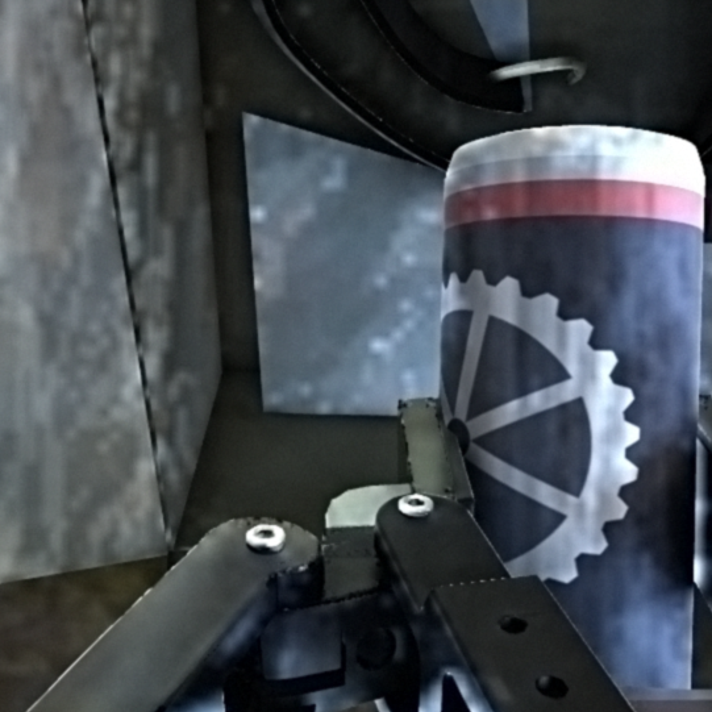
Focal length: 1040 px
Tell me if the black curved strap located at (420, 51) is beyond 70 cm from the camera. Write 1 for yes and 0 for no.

0

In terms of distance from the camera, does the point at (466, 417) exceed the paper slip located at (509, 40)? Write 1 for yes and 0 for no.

0

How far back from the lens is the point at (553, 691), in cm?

8.9 cm.

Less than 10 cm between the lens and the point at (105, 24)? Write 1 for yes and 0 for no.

0

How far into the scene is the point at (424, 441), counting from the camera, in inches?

6.0 in.

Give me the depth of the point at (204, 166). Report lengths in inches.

16.4 in.

